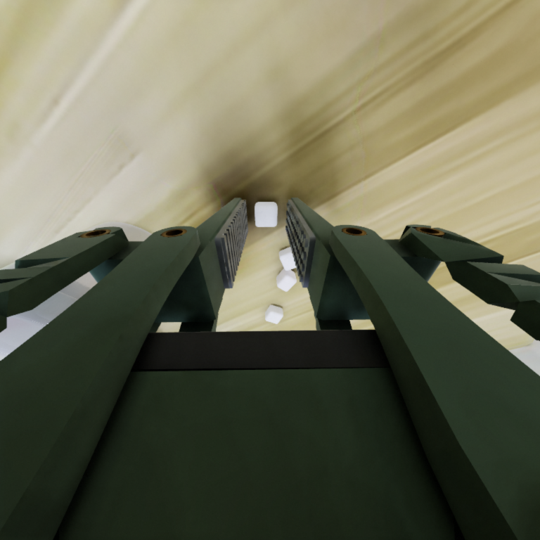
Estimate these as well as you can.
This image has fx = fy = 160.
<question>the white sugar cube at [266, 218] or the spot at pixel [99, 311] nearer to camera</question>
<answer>The spot at pixel [99, 311].</answer>
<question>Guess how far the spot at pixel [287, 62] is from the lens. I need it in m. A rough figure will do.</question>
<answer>0.08 meters.</answer>
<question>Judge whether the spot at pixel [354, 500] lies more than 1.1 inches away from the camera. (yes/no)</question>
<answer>No.</answer>
